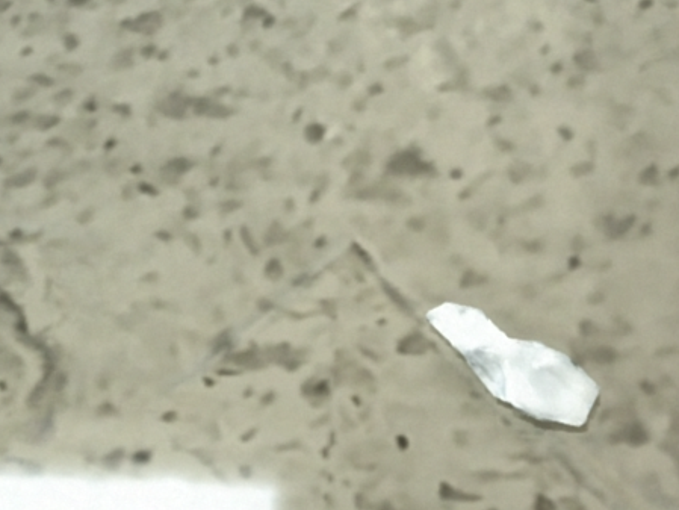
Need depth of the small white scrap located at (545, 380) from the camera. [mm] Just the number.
137

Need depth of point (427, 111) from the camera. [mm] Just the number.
161

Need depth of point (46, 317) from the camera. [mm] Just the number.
144

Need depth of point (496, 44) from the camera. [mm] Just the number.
167

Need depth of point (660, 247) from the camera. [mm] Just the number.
149

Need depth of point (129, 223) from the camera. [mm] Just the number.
151

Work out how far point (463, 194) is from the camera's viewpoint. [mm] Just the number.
154

